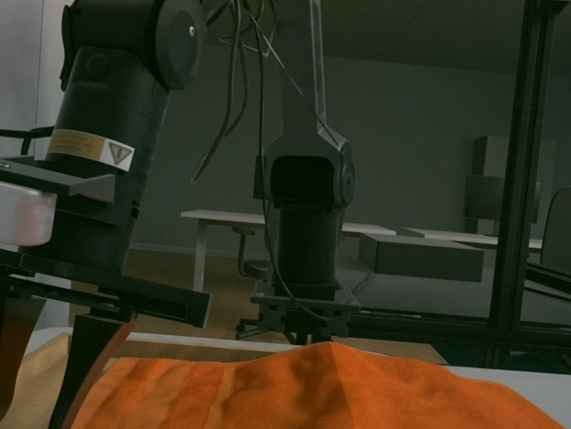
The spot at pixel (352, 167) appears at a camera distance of 24.3 in.
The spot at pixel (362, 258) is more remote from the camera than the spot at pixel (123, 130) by 38.8 in.
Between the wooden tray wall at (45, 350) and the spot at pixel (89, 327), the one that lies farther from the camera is the wooden tray wall at (45, 350).
